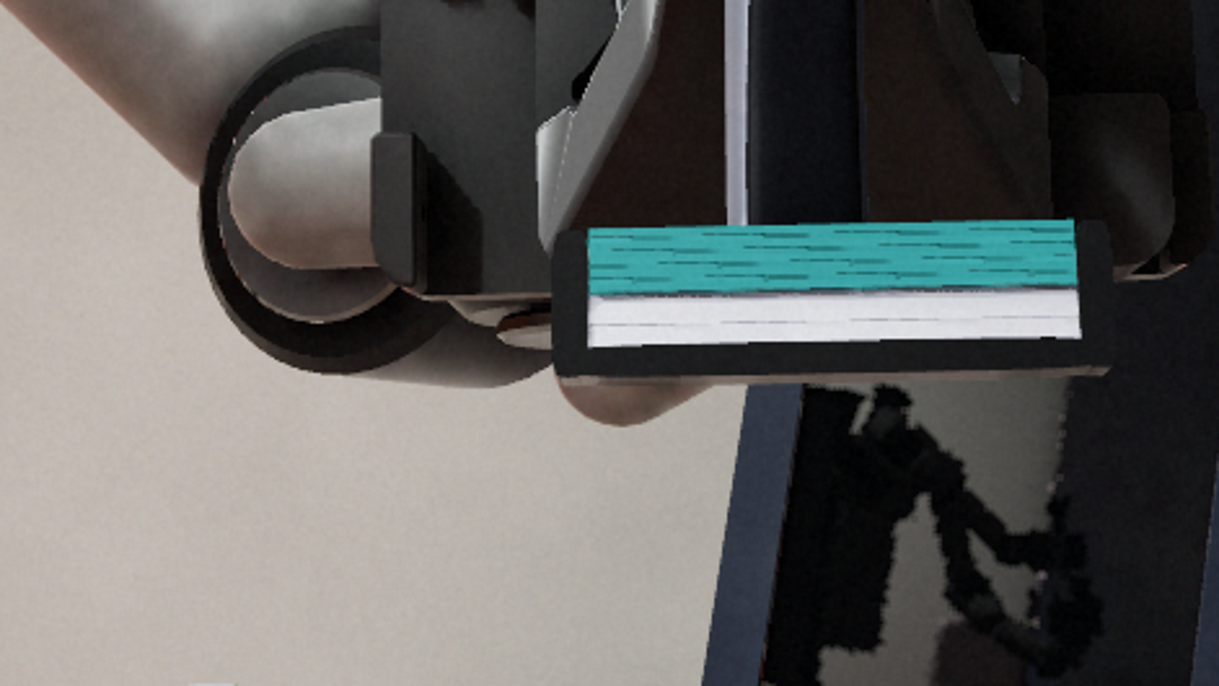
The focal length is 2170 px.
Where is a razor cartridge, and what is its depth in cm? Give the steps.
Position in the image: (762, 317)
Edges: (551, 309), (1115, 298)
Apparent size = sqrt((1115 - 551)^2 + (309 - 298)^2) = 564 px
Real size: about 4.0 cm
Depth = focal length * real size / apparent size = 2170 * 4.0 / 564 = 15.4 cm
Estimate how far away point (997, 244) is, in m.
0.16
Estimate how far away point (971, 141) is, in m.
0.22
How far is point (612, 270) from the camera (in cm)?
15.5
